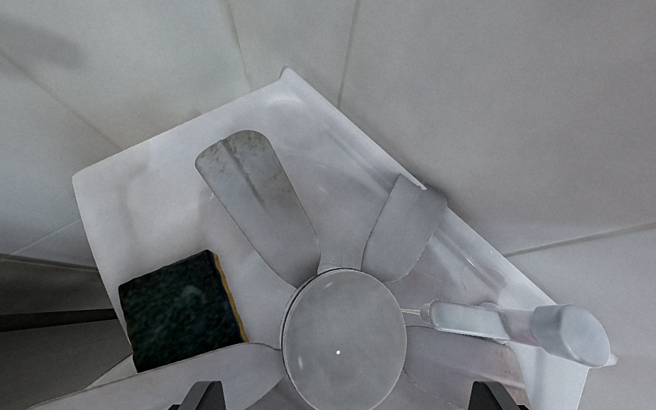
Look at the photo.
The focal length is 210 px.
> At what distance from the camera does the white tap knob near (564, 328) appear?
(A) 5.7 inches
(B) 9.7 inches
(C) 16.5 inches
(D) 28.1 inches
(A)
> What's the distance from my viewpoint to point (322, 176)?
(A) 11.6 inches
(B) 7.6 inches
(A)
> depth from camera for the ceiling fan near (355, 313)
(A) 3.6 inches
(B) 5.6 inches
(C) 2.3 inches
(B)
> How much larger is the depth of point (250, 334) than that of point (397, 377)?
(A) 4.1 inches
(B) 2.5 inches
(B)
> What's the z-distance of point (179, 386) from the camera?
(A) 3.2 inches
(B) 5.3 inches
(B)
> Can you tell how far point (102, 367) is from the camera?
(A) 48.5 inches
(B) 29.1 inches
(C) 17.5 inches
(B)
